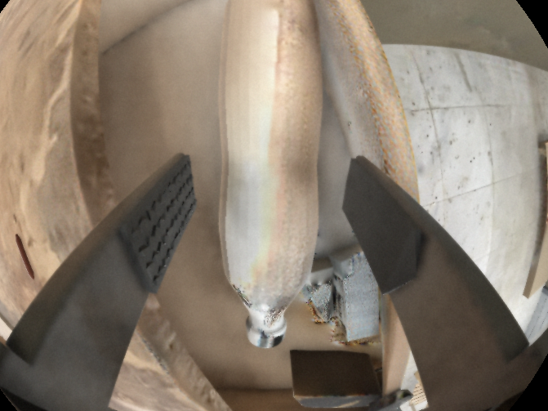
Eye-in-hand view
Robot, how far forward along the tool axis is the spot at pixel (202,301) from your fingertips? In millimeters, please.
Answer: approximately 26 millimeters
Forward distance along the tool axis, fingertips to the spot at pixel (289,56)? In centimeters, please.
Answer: approximately 2.4 centimeters
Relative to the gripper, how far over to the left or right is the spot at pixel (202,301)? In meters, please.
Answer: left: 0.057 meters
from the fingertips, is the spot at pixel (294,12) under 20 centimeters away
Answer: yes
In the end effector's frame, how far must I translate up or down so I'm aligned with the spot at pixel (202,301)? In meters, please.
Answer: down: 0.127 meters
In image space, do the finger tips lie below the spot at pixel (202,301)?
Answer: no
